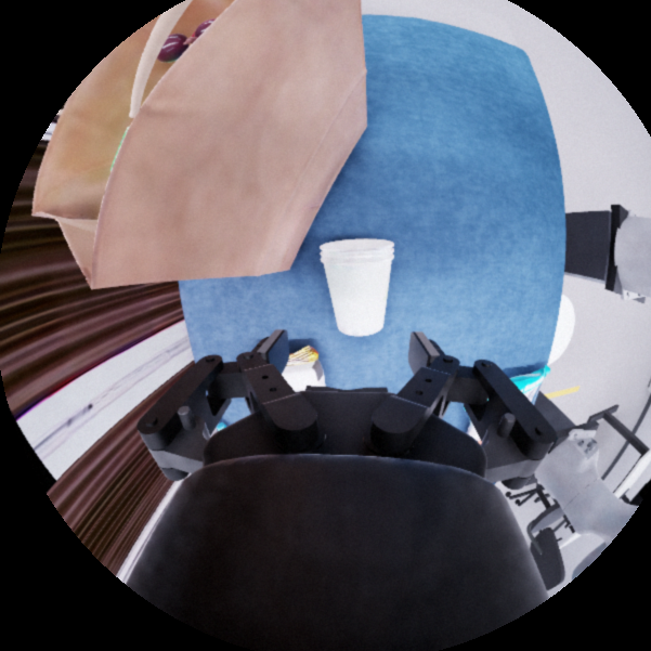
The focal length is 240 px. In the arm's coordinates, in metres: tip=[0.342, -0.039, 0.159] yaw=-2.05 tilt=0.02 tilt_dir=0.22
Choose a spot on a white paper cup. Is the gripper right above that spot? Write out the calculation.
White paper cup: pixel (365, 313)
Going straight down, the gripper lands at: (351, 309)
Error right in the image ≈ 0.013 m
Error up in the image ≈ -0.004 m
Image right, in the arm's axes = (cos(yaw), sin(yaw)) = (cos(-2.05), sin(-2.05)) = (-0.461, -0.887)
Image up, in the arm's axes = (-sin(yaw), cos(yaw)) = (0.887, -0.461)
Move = error right · image right + error up · image up = 0.013 · (-0.461, -0.887) + (-0.004) · (0.887, -0.461) = (-0.010, -0.010) m
Target = tip + move = (0.342, -0.039) + (-0.010, -0.010) = (0.332, -0.049) m
Distance to move = √((-0.010)² + (-0.010)²) = 0.014 m
Lined up (within 0.02 m)? 0.014 < 0.02, so yes
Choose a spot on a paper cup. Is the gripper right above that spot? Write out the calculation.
Paper cup: pixel (353, 250)
Going straight down, the gripper lands at: (351, 309)
Error right in the image ≈ 0.001 m
Error up in the image ≈ 0.058 m
Image right, in the arm's axes = (cos(yaw), sin(yaw)) = (cos(-2.05), sin(-2.05)) = (-0.461, -0.887)
Image up, in the arm's axes = (-sin(yaw), cos(yaw)) = (0.887, -0.461)
Move = error right · image right + error up · image up = 0.001 · (-0.461, -0.887) + 0.058 · (0.887, -0.461) = (0.051, -0.028) m
Target = tip + move = (0.342, -0.039) + (0.051, -0.028) = (0.393, -0.067) m
Distance to move = √(0.051² + (-0.028)²) = 0.058 m
Lined up (within 0.02 m)? 0.058 ≥ 0.02, so no
